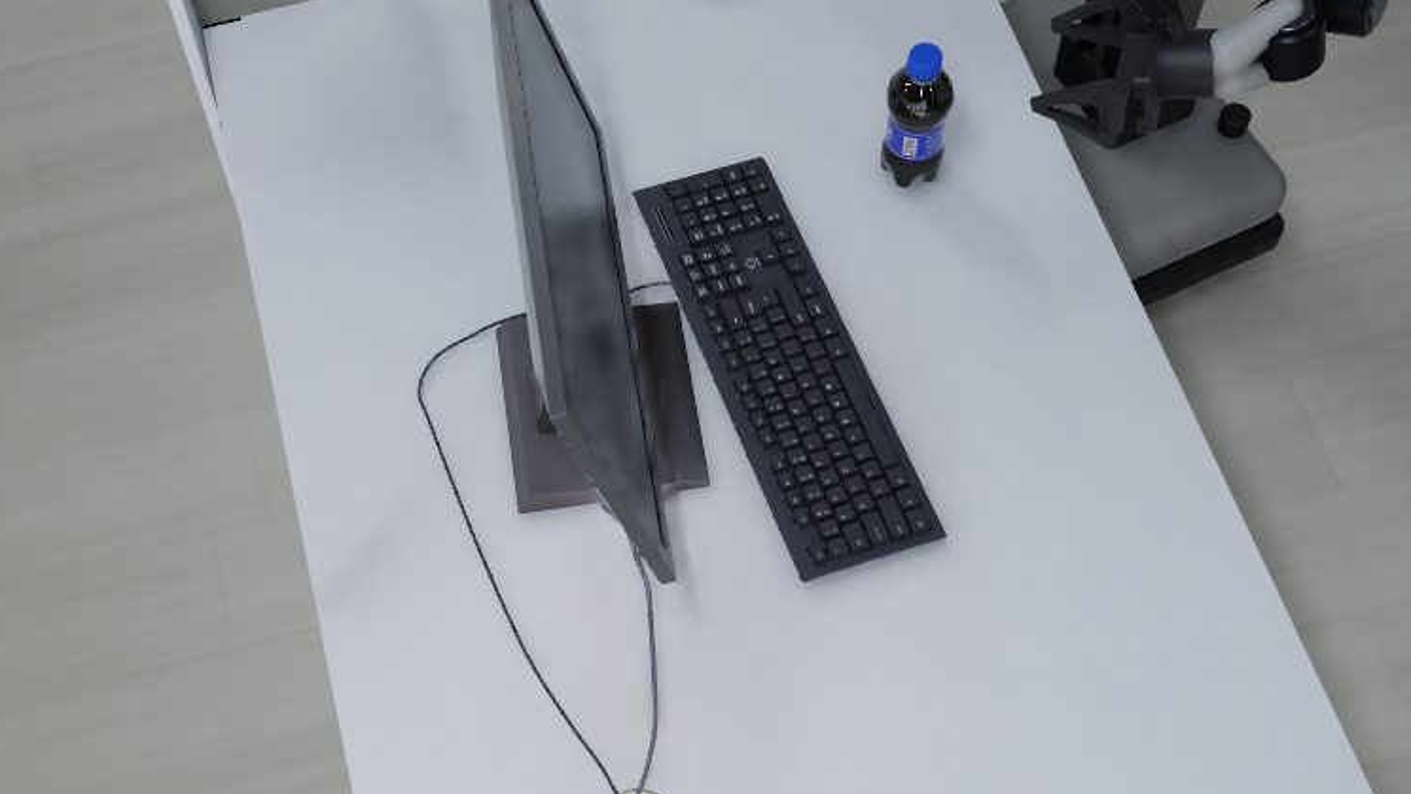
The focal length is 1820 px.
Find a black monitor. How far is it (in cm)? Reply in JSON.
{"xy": [631, 440], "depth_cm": 144.5}
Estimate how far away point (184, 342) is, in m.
2.622
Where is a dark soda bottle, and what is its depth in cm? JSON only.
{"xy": [910, 114], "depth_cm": 165.2}
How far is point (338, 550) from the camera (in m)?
1.611
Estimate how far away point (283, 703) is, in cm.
236.4
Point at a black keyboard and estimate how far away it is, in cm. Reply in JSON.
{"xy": [756, 302], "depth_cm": 167.6}
